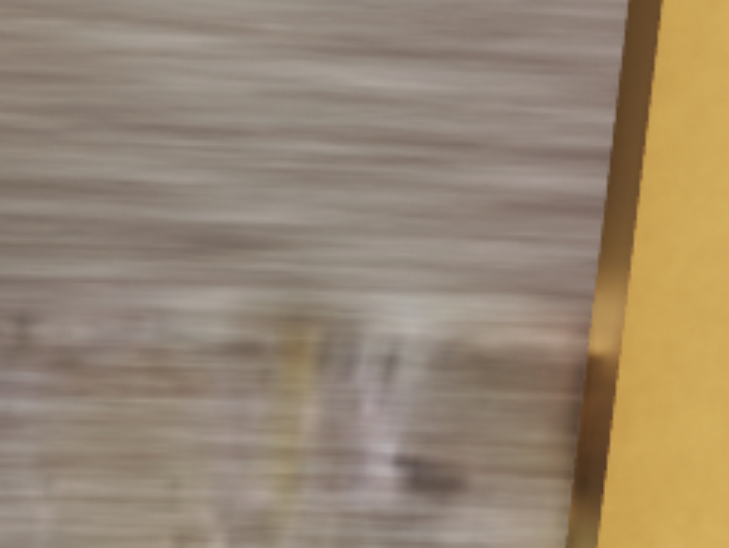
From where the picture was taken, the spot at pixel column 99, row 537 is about 1.63 m away.
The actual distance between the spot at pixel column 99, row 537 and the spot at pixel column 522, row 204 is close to 0.25 m.
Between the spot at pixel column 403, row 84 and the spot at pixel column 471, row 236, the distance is 0.08 m.
